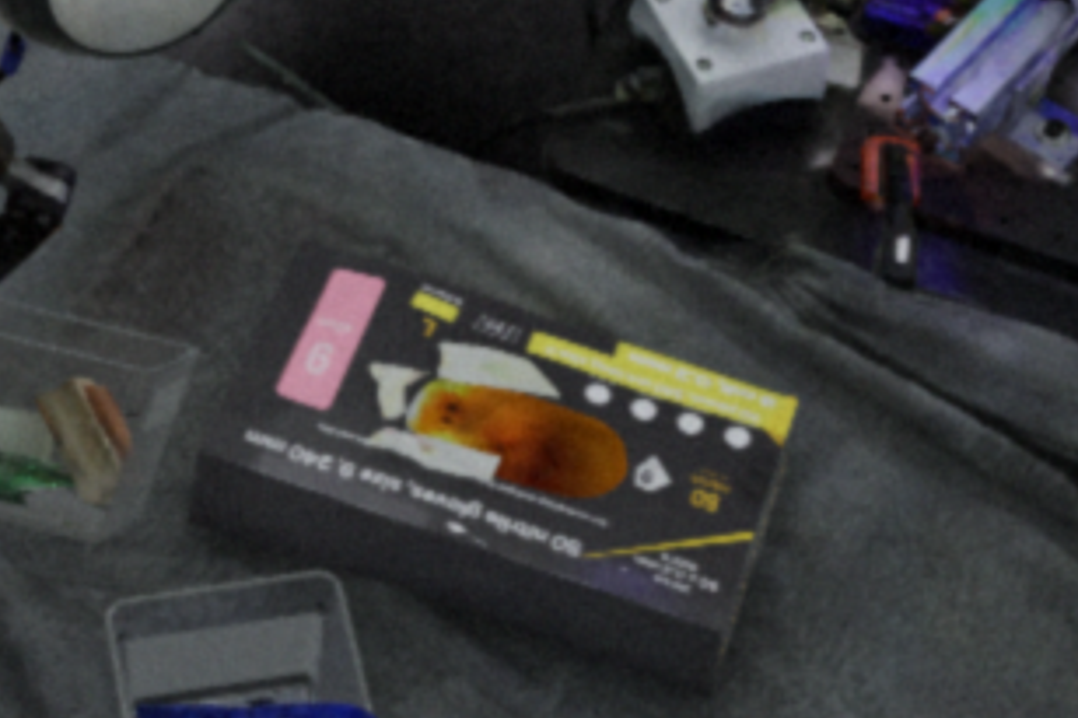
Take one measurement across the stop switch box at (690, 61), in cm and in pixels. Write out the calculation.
Physical size ~ 10.5 cm
Endpoints: (612, 97), (804, 11)
Size in pixels = sqrt((804 - 612)**2 + (97 - 11)**2) = 210 px
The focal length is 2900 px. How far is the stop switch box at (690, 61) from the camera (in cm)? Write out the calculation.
Depth = focal length * physical size / size in pixels = 2900 * 10.5 / 210 = 145.0 cm
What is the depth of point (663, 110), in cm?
148.3
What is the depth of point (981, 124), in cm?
144.6
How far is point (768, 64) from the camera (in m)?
1.44
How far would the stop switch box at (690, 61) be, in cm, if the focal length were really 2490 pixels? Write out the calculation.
Depth = focal length * physical size / size in pixels = 2490 * 10.5 / 210 = 124.5 cm
